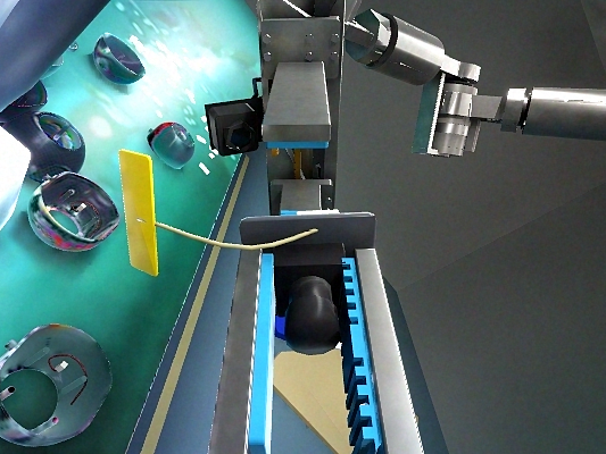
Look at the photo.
**Question:** Between the translucent housing @ (71,350) and the spot at (197,0), how far is it (millimeters)?
**Answer:** 1344 millimetres.

**Question:** How far are the spot at (68,193) and the spot at (167,208) from each other (millimeters)?
**Answer:** 164 millimetres.

**Question:** Measured from the camera, is the spot at (197,0) farther than the translucent housing @ (71,350)? Yes or no?
**Answer:** Yes.

**Question:** Say which is more distant from the camera: the spot at (167,208) or the spot at (296,393).
**Answer:** The spot at (296,393).

**Question:** Please report the distance between the lens and the spot at (68,193). I need it in millimeters.
**Answer:** 337 millimetres.

**Question:** How far is the spot at (196,292) from the spot at (3,125) (millimeters)?
**Answer:** 1455 millimetres.

**Question:** So how far is the spot at (296,393) from the spot at (406,77) (millimeters)?
**Answer:** 1774 millimetres.

**Question:** Estimate the camera's range to the spot at (196,292). I need it in millimeters.
**Answer:** 1722 millimetres.

